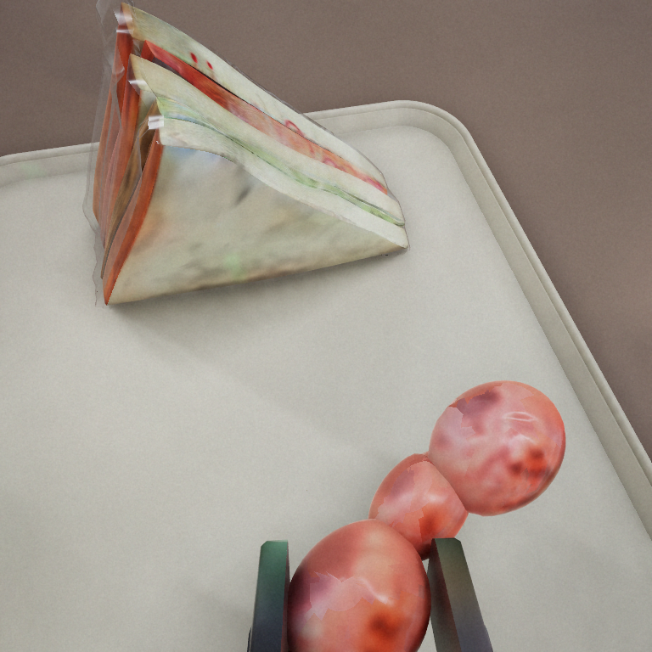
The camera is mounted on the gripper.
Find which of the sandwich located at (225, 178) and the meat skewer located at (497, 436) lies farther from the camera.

sandwich

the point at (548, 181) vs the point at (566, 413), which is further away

point at (548, 181)

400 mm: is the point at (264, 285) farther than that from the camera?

No.

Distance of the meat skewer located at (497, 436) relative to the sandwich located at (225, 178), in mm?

108

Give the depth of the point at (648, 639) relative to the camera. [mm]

173

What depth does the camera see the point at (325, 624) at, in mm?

104

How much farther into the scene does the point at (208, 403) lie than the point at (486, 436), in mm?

76

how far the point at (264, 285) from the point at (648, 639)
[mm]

203

